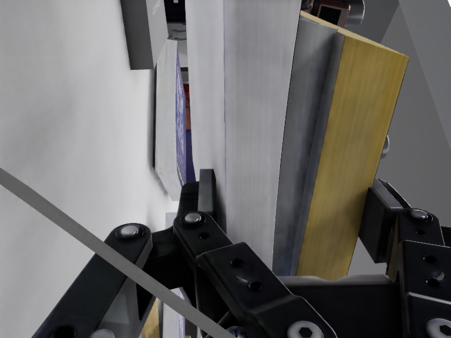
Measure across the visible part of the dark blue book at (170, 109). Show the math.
Physical span ≈ 27.4 cm
Edges: (170, 39), (170, 197)
Span in the image = 197 − 39 = 158 px
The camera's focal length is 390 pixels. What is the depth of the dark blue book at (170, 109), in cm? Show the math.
Distance from the camera = focal length × physical span ÷ span in the image = 390 × 27.4 ÷ 158 = 67.6 cm
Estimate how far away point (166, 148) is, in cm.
59.7
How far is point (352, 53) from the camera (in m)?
0.120
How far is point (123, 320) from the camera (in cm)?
9.7
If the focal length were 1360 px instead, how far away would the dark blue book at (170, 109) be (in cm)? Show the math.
Distance from the camera = focal length × physical span ÷ span in the image = 1360 × 27.4 ÷ 158 = 235.8 cm
